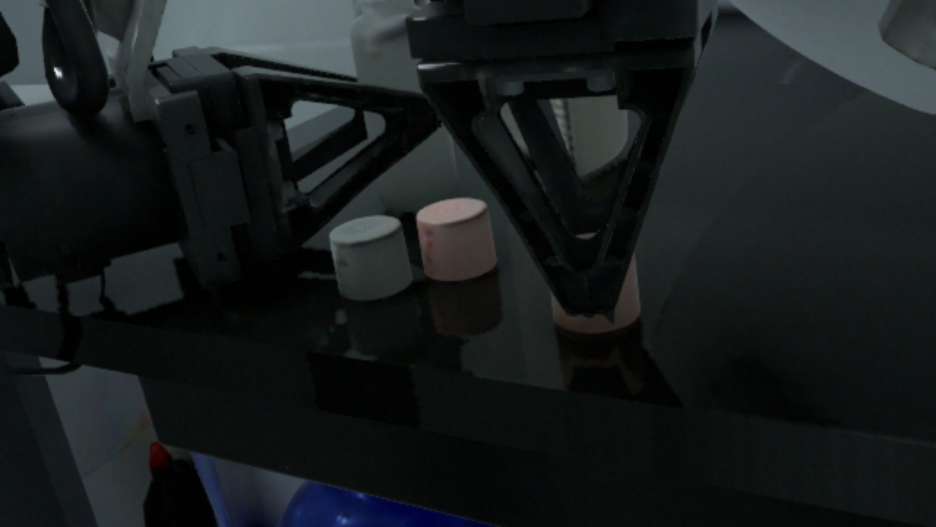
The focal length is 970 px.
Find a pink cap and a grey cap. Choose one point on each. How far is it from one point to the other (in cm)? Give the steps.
Pink cap: at (454, 240), depth: about 30.6 cm
Grey cap: at (370, 262), depth: about 30.2 cm
Offset in the image plane: about 2.7 cm
Depth offset = 30.6 - 30.2 = 0.4 cm
Total distance = sqrt(offset in the image plane^2 + depth offset^2) = sqrt(2.7^2 + 0.4^2) = 2.7 cm
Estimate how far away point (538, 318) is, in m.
0.278
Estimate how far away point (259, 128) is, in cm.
31.8
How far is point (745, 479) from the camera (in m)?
0.223
